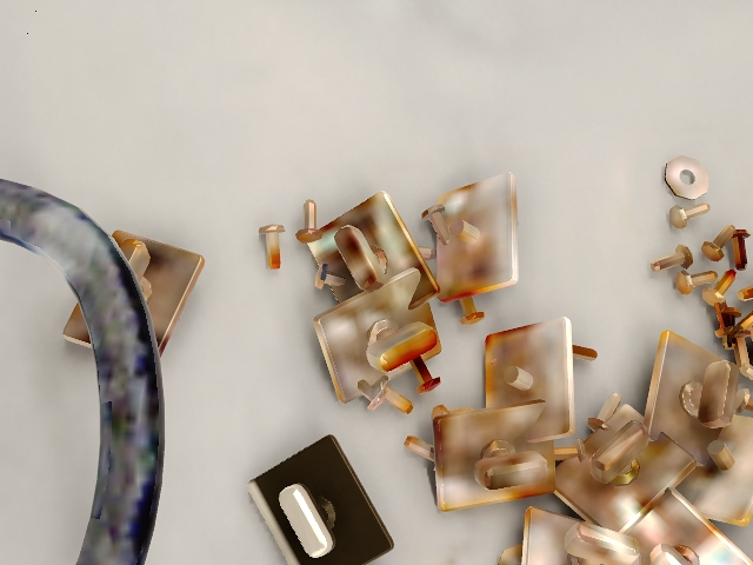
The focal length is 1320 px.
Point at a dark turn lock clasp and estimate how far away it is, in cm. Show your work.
Pixel: (322, 509)
Edge pixels: (275, 539), (365, 489)
Span in pixels = sqrt((365 - 275)^2 + (539 - 489)^2) = 103 px
Actual span ≈ 2.0 cm
Distance from the camera = focal length * actual span / span in pixels = 1320 * 2.0 / 103 = 25.6 cm
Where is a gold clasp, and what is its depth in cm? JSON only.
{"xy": [359, 332], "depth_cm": 26.4}
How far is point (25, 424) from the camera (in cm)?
25.2
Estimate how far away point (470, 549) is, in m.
0.27
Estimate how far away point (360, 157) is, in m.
0.29
